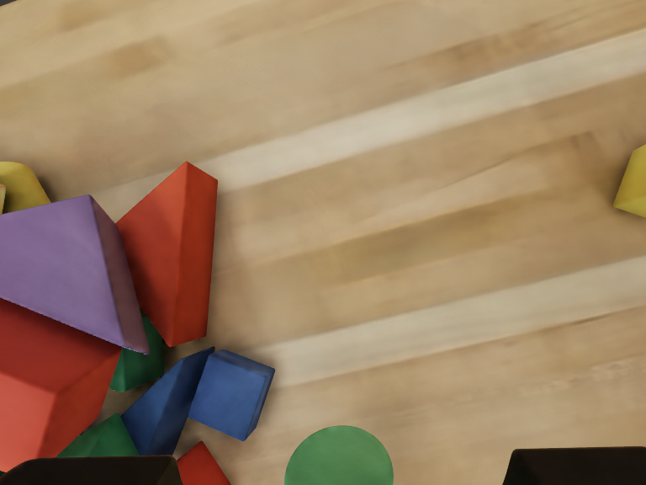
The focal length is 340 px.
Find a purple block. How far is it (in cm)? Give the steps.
Location: (49, 243)
Opposite edges: (25, 307), (69, 198)
Size in the image = √((69 − 25)² + (307 − 198)²) = 118 px
Actual size ≈ 5.1 cm
Distance from the camera = focal length × actual size / size in the image = 340 × 5.1 / 118 = 14.7 cm
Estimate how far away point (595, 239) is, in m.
0.200
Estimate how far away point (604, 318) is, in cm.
19.5
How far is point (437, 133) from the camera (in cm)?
21.8
